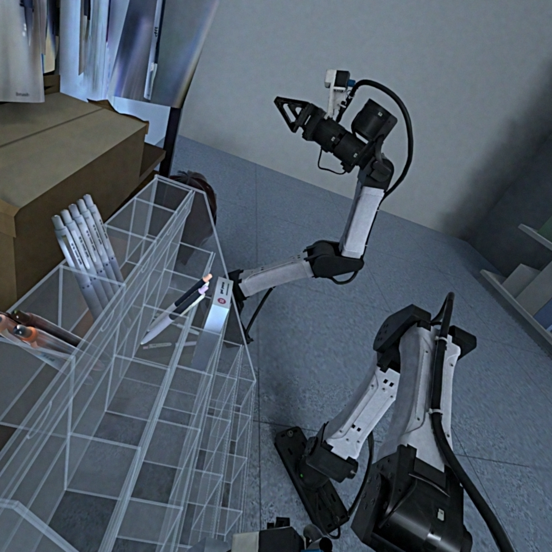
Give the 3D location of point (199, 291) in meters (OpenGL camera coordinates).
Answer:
(-0.097, -0.019, -0.422)

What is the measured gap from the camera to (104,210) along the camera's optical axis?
47.8cm

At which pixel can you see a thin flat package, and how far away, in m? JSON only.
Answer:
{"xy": [155, 56], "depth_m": 0.686}

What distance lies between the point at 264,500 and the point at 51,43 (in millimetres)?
846

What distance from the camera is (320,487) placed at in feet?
2.14

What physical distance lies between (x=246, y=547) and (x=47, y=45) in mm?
685

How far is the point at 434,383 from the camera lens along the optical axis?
1.208 feet

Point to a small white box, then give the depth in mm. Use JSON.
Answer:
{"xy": [213, 319], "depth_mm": 528}

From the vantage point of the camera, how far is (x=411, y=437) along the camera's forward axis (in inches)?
12.85

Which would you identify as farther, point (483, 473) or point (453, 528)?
point (483, 473)

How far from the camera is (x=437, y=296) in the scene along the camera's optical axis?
172.9 cm

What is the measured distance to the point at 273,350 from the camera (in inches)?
38.14

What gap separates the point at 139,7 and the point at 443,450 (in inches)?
40.00

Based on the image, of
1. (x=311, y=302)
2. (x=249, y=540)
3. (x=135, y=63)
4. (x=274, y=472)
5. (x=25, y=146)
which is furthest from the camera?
(x=311, y=302)

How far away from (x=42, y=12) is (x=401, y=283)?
5.408ft

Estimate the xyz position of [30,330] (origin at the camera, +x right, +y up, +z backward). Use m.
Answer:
(-0.151, -0.034, -0.205)

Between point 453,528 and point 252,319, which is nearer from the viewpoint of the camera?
point 453,528

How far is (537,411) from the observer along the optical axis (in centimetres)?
121.3

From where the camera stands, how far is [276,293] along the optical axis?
1.21 meters
